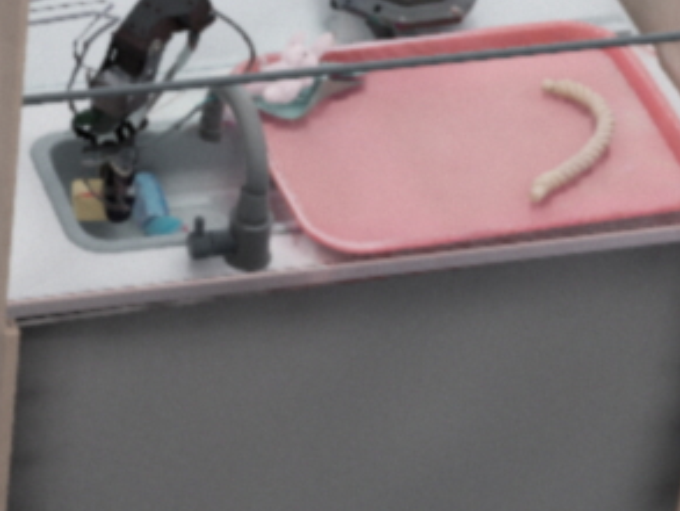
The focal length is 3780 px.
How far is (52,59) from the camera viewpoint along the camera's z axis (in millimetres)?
3637

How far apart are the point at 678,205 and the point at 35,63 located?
63.4 centimetres

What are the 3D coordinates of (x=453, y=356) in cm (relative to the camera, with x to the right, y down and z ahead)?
(10.6, 9.4, 352.7)

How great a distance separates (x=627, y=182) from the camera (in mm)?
3547

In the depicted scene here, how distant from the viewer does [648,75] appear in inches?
144.08

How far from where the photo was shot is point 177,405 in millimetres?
3448

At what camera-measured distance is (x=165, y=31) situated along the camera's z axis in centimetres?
336.8

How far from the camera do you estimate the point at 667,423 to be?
3.685 metres

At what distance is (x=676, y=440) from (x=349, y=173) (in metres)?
0.455

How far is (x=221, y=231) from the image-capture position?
3.378m

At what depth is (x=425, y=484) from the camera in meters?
3.624

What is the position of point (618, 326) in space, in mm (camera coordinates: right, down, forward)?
(263, 67, 3575)

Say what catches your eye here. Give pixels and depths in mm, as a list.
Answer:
- cream twisted rope (602, 110): 3595 mm

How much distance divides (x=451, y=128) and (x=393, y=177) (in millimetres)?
101

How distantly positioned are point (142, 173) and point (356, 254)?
0.247 m
